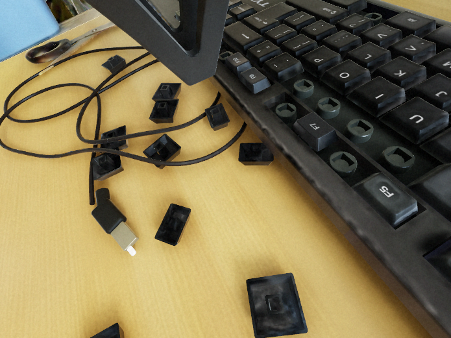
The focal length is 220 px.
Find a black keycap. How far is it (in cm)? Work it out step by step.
Location: (217, 112)
Edges: (208, 120), (226, 113)
Span in pixels = sqrt((226 - 208)**2 + (120 - 113)**2) = 19 px
Actual span ~ 1.2 cm
Depth = focal length * actual span / span in pixels = 220 * 1.2 / 19 = 13.9 cm
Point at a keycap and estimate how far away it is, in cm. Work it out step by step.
Location: (270, 300)
Edges: (250, 310), (300, 302)
Span in pixels = sqrt((300 - 250)**2 + (310 - 302)**2) = 51 px
Actual span ~ 1.8 cm
Depth = focal length * actual span / span in pixels = 220 * 1.8 / 51 = 7.8 cm
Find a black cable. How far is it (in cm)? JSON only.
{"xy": [135, 135], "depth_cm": 13.5}
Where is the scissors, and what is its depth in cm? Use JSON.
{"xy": [35, 54], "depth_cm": 25.8}
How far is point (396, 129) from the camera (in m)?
0.094
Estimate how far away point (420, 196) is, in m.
0.076
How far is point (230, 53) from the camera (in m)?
0.151
